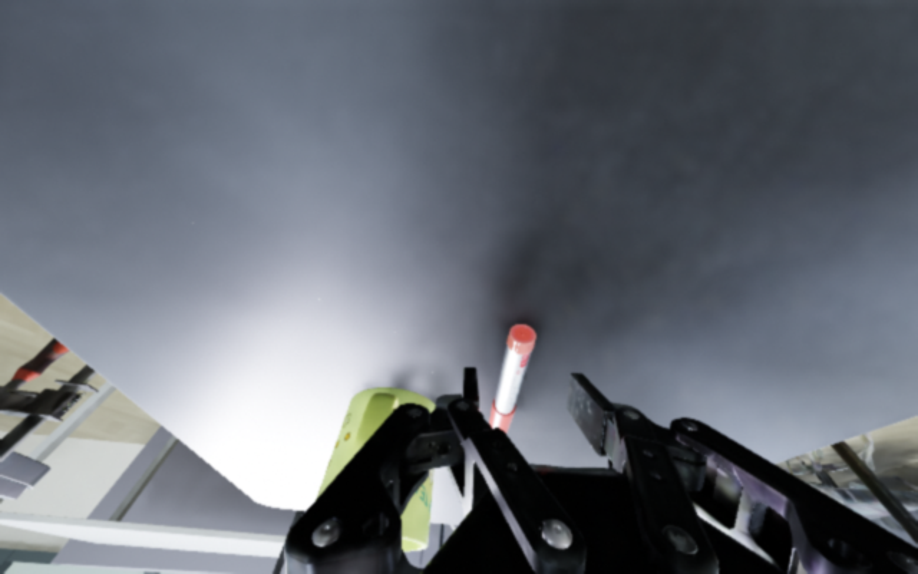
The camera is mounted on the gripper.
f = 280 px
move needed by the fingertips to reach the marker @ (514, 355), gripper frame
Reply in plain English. 0.1 cm to the left, 1.0 cm up and 1.8 cm forward, gripper frame.
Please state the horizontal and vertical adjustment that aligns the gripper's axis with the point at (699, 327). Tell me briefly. Just 11.4 cm to the right and 2.7 cm up.
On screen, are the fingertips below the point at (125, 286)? Yes.
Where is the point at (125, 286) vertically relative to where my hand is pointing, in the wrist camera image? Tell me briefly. Approximately 5.3 cm up.
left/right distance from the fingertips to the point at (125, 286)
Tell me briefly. From here, 24.2 cm to the left.
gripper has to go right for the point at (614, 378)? Yes
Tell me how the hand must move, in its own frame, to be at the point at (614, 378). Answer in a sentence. In the gripper's frame, the offset from the fingertips to the point at (614, 378) is 8.3 cm to the right, 2.3 cm down and 5.8 cm forward.
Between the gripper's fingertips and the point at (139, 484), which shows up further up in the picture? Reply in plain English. The gripper's fingertips are further up in the picture.
